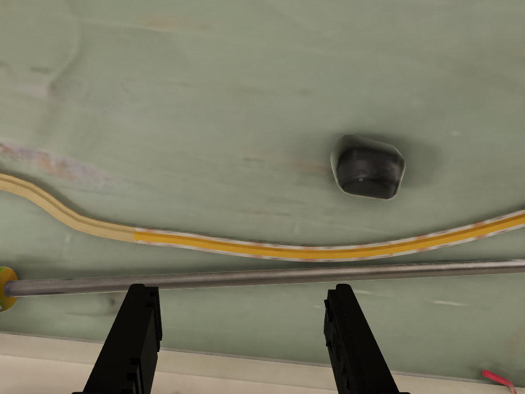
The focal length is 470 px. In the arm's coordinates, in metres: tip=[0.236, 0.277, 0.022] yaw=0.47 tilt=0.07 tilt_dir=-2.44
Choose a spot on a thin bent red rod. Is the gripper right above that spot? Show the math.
Thin bent red rod: at (496, 378)
Where the gripper would land: (254, 176)
Error right in the image ≈ 0.121 m
Error up in the image ≈ -0.103 m
Image right, in the arm's axes = (cos(yaw), sin(yaw)) = (cos(0.47), sin(0.47)) = (0.892, 0.453)
Image up, in the arm's axes = (-sin(yaw), cos(yaw)) = (-0.453, 0.892)
Move = error right × image right + error up × image up = 0.121 × (0.892, 0.453) + (-0.103) × (-0.453, 0.892) = (0.155, -0.037) m
Goal = tip + move = (0.236, 0.277) + (0.155, -0.037) = (0.391, 0.240) m
Distance to move = √(0.155² + (-0.037)²) = 0.159 m
Lined up (within 0.02 m)? 0.159 ≥ 0.02, so no
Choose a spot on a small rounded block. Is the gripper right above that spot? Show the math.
Small rounded block: at (357, 155)
Where the gripper would land: (254, 176)
Error right in the image ≈ 0.039 m
Error up in the image ≈ 0.016 m
Image right, in the arm's axes = (cos(yaw), sin(yaw)) = (cos(0.47), sin(0.47)) = (0.892, 0.453)
Image up, in the arm's axes = (-sin(yaw), cos(yaw)) = (-0.453, 0.892)
Move = error right × image right + error up × image up = 0.039 × (0.892, 0.453) + 0.016 × (-0.453, 0.892) = (0.028, 0.032) m
Goal = tip + move = (0.236, 0.277) + (0.028, 0.032) = (0.264, 0.309) m
Distance to move = √(0.028² + 0.032²) = 0.043 m
Lined up (within 0.02 m)? 0.043 ≥ 0.02, so no
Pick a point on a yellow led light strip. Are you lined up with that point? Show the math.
Yellow led light strip: at (361, 249)
Where the gripper would land: (254, 176)
Error right in the image ≈ 0.048 m
Error up in the image ≈ -0.032 m
Image right, in the arm's axes = (cos(yaw), sin(yaw)) = (cos(0.47), sin(0.47)) = (0.892, 0.453)
Image up, in the arm's axes = (-sin(yaw), cos(yaw)) = (-0.453, 0.892)
Move = error right × image right + error up × image up = 0.048 × (0.892, 0.453) + (-0.032) × (-0.453, 0.892) = (0.057, -0.007) m
Goal = tip + move = (0.236, 0.277) + (0.057, -0.007) = (0.293, 0.270) m
Distance to move = √(0.057² + (-0.007)²) = 0.057 m
Lined up (within 0.02 m)? 0.057 ≥ 0.02, so no
